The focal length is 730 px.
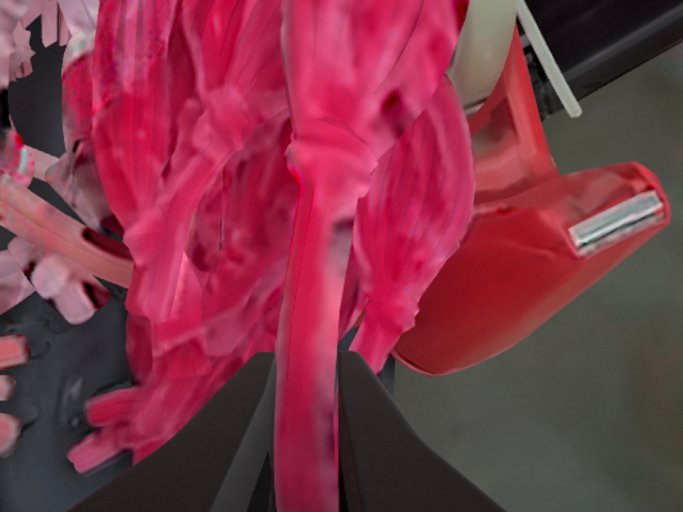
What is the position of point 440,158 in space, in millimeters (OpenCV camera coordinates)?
(26, -26, 195)

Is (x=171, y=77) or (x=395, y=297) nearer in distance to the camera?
(x=171, y=77)

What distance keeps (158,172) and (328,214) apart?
0.241 feet

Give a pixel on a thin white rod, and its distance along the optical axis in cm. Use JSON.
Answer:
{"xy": [551, 71], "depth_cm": 33.9}

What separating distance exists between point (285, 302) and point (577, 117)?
0.270m

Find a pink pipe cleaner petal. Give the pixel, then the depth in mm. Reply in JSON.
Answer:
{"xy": [406, 53], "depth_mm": 130}

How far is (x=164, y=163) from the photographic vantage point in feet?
0.588

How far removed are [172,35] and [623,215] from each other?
0.393 feet

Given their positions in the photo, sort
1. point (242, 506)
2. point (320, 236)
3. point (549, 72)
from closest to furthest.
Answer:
point (242, 506) < point (320, 236) < point (549, 72)

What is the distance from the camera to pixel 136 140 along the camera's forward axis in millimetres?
181

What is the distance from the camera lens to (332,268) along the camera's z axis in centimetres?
11.6

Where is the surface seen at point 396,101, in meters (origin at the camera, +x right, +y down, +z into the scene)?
(0.010, -0.028, 0.131)

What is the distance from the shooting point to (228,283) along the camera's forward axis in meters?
0.186

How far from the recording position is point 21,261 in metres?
0.180

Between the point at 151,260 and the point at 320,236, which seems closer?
the point at 320,236

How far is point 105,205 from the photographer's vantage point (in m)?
0.188

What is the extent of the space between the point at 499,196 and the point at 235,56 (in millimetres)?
115

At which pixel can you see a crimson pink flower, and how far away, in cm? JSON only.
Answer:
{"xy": [244, 81], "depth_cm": 16.4}

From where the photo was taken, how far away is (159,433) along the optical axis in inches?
8.15

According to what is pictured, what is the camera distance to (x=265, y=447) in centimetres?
9.1
